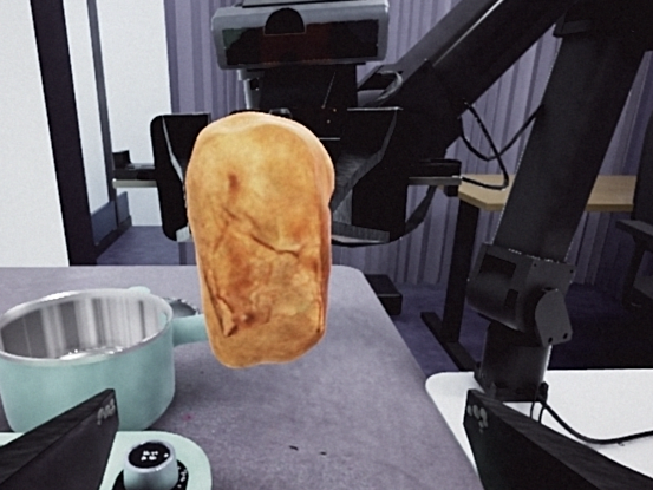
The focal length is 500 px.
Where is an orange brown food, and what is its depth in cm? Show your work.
Position in the image: (246, 299)
Endpoints: (259, 113), (259, 363)
Size in the image = 363 − 113 = 250 px
Real size ≈ 8.7 cm
Depth = focal length × real size ÷ size in the image = 500 × 8.7 ÷ 250 = 17.4 cm
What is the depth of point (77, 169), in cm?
169.4
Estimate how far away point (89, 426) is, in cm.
10.4
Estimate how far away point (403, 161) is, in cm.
22.7
